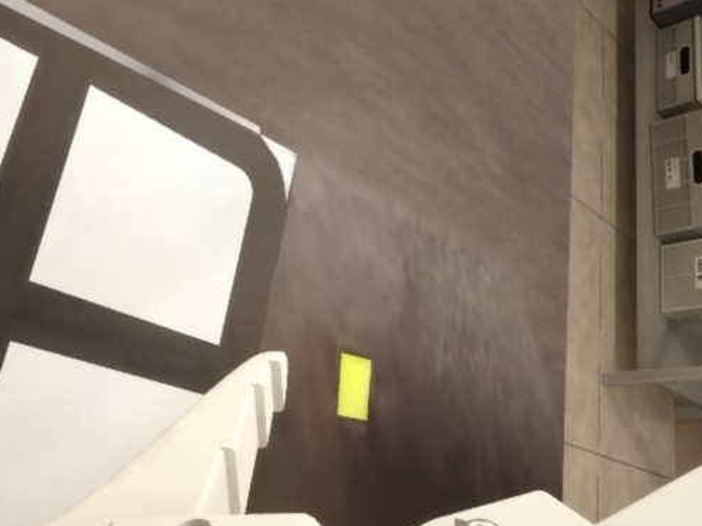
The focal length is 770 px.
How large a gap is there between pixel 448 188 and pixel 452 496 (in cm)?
10.8

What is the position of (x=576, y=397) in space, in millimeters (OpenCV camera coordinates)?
(512, 305, 1741)

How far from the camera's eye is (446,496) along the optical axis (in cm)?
25.5

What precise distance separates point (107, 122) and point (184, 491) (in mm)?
109

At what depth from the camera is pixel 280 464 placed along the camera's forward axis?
210mm

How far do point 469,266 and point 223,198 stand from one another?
0.109 metres

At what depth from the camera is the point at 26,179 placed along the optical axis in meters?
0.173

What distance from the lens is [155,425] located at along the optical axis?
186 mm

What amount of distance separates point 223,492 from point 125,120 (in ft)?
0.352

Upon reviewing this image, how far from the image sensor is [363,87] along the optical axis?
0.258m

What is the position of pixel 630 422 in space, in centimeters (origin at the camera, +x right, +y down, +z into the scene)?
(69.4, 39.7, 190.2)

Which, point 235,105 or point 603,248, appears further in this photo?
point 603,248

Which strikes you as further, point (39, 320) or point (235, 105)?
point (235, 105)

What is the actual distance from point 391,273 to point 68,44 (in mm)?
119

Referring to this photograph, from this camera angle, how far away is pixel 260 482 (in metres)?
0.204

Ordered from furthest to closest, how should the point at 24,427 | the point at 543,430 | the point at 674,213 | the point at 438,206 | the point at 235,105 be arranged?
1. the point at 674,213
2. the point at 543,430
3. the point at 438,206
4. the point at 235,105
5. the point at 24,427

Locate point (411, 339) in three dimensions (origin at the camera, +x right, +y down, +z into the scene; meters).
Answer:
(0.020, 0.025, 0.255)

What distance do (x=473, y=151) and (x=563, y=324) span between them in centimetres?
8.6

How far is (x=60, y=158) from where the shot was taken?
0.179 meters

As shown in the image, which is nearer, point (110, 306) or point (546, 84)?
point (110, 306)

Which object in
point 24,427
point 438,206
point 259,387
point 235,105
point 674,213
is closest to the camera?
point 259,387

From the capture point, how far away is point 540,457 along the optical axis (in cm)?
29.7

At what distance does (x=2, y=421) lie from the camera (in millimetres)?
162
